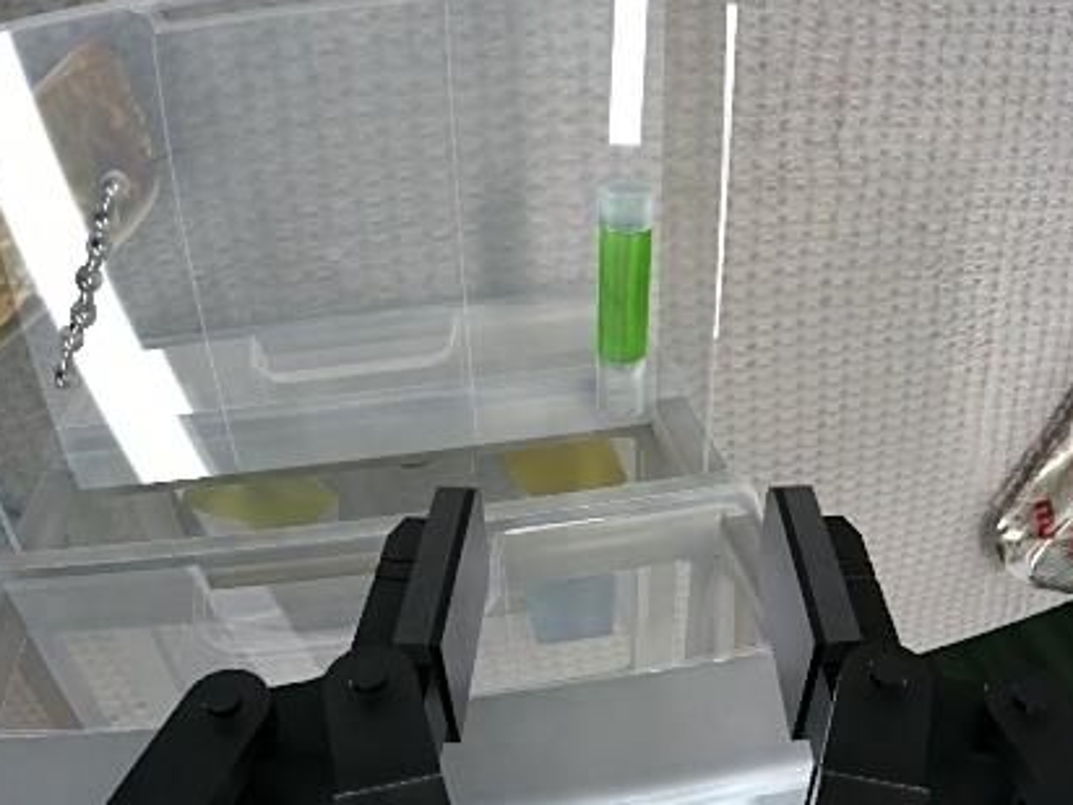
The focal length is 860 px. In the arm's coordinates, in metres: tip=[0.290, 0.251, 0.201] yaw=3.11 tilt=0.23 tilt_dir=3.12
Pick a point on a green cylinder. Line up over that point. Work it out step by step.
Green cylinder: pixel (631, 326)
Where the gripper would land: (520, 269)
Offset right in the image: about 0.028 m
Offset up in the image: about -0.014 m
Image right, in the arm's axes = (cos(yaw), sin(yaw)) = (cos(3.11), sin(3.11)) = (-1.000, 0.032)
Image up, in the arm's axes = (-sin(yaw), cos(yaw)) = (-0.032, -1.000)
Move = offset right * image right + offset up * image up = 0.028 * (-1.000, 0.032) + (-0.014) * (-0.032, -1.000) = (-0.028, 0.015) m
Target = tip + move = (0.290, 0.251) + (-0.028, 0.015) = (0.262, 0.266) m
Length of the move = sqrt((-0.028)^2 + 0.015^2) = 0.032 m
Lined up before moving (within 0.02 m)? 0.032 >= 0.02, so no
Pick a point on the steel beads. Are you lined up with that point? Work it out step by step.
Steel beads: pixel (100, 251)
Where the gripper would land: (520, 269)
Offset right in the image: about -0.115 m
Offset up in the image: about 0.023 m
Image right, in the arm's axes = (cos(yaw), sin(yaw)) = (cos(3.11), sin(3.11)) = (-1.000, 0.032)
Image up, in the arm's axes = (-sin(yaw), cos(yaw)) = (-0.032, -1.000)
Move = offset right * image right + offset up * image up = -0.115 * (-1.000, 0.032) + 0.023 * (-0.032, -1.000) = (0.114, -0.027) m
Target = tip + move = (0.290, 0.251) + (0.114, -0.027) = (0.404, 0.224) m
Length of the move = sqrt(0.114^2 + (-0.027)^2) = 0.117 m
Lined up (within 0.02 m)? 0.117 >= 0.02, so no
